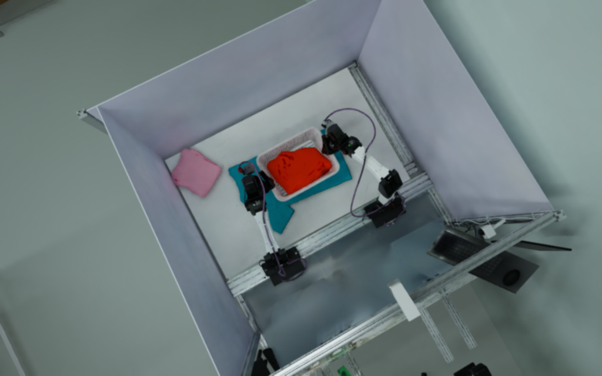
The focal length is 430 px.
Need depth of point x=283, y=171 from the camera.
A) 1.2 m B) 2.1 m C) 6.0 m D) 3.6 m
B
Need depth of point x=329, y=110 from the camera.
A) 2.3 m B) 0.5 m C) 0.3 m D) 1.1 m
A
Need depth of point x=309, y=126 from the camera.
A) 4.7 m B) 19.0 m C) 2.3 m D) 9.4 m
C
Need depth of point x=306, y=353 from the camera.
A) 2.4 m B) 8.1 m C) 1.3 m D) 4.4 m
C
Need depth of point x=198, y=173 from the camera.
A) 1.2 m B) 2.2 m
B
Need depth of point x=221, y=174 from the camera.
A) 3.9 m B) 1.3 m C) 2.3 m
C
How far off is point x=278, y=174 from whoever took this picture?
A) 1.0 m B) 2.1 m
B
